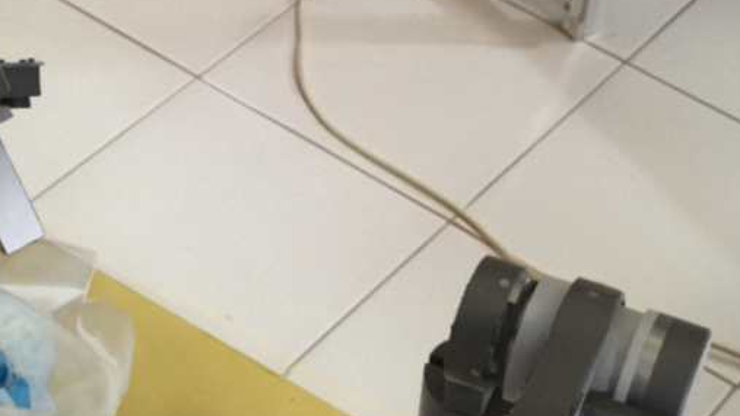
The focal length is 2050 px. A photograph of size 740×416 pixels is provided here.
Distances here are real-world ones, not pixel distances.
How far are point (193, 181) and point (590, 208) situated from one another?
36.9 centimetres

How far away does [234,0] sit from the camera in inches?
82.44

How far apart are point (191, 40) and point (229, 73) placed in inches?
2.47

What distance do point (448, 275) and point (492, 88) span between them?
265 millimetres

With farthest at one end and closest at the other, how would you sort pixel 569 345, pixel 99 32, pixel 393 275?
pixel 99 32 → pixel 393 275 → pixel 569 345

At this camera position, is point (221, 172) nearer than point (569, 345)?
No

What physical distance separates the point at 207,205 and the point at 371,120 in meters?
0.198

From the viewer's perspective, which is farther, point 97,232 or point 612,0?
point 612,0

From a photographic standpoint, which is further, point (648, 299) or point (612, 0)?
point (612, 0)

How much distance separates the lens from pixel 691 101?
2.034 metres

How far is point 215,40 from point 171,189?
0.220 m

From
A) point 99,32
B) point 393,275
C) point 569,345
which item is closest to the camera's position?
point 569,345

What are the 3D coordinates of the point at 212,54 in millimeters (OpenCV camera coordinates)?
(-156, -152, 2030)

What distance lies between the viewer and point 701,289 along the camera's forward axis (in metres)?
1.847

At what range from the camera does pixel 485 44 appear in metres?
2.074

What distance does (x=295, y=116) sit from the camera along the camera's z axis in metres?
1.974

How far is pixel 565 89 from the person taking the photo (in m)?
2.032

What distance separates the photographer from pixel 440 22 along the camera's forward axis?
209.4 cm

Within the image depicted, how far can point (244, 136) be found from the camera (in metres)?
1.947

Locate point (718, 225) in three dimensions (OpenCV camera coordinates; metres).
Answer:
(0.323, 0.016, 1.909)

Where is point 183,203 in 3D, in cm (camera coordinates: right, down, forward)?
(-17.1, -0.4, 187.5)

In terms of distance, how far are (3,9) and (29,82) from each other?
3.293 feet

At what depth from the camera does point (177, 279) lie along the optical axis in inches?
71.08
